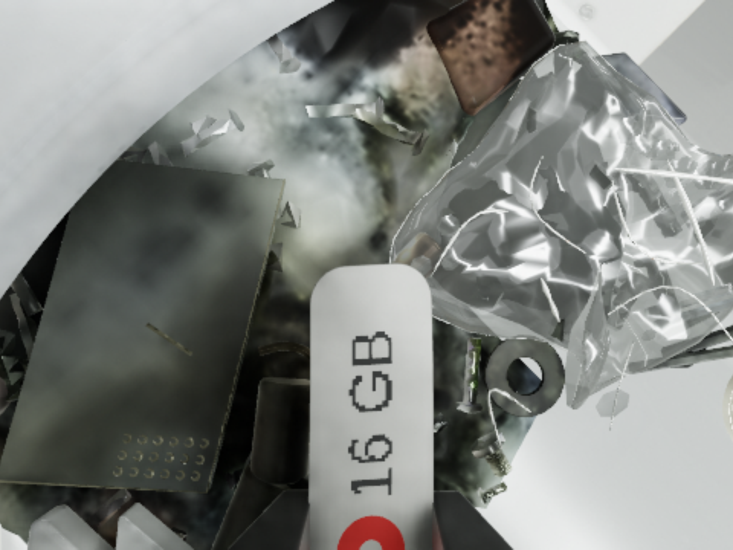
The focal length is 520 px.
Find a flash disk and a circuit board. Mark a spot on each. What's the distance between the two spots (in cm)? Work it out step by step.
Flash disk: at (373, 344), depth ≈ 7.0 cm
Circuit board: at (110, 317), depth ≈ 8.1 cm
Gap in the image plane ≈ 4.1 cm
Depth gap = 8.1 - 7.0 = 1.1 cm
Total distance = sqrt(gap in the image plane^2 + depth gap^2) = sqrt(4.1^2 + 1.1^2) = 4.2 cm
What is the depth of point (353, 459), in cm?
6.9
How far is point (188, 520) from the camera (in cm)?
9.0
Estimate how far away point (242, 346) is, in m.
0.083
